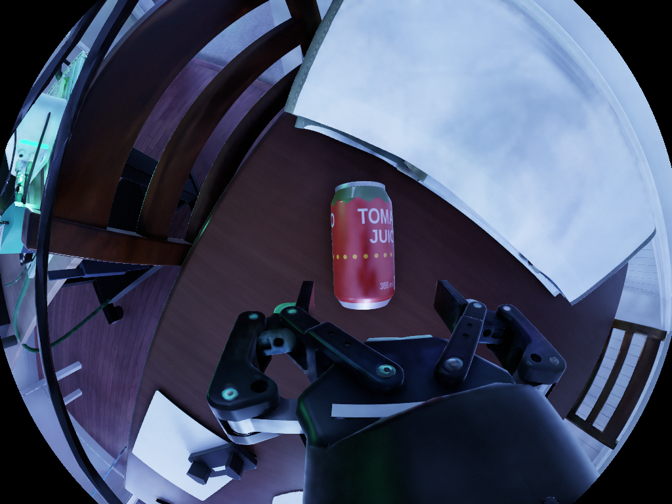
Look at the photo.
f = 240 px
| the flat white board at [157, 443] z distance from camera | 0.262 meters. |
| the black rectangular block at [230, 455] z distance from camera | 0.250 meters. |
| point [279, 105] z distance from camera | 0.340 meters. |
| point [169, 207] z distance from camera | 0.246 meters. |
